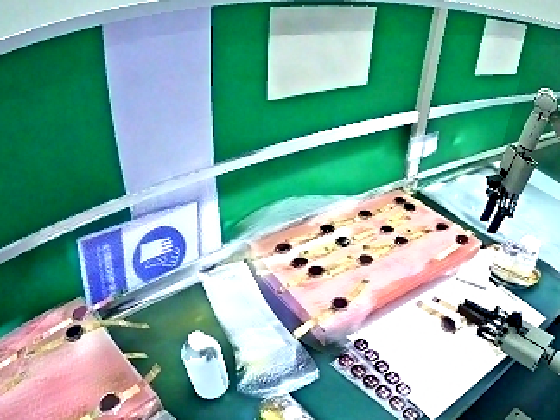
Camera distance of the pink rectangular block at (303, 208)?
Around 1.101 m.

Does the white bottle at (210, 381) fall at a range of less than 0.5 m from the camera? Reply YES or NO.
NO.

From the viewpoint of this shot, is the spot at pixel (453, 277) under 1.5 m away? Reply YES or NO.
YES.

From the pink rectangular block at (303, 208), how far is the white bottle at (210, 381)?
My estimate is 0.537 m.

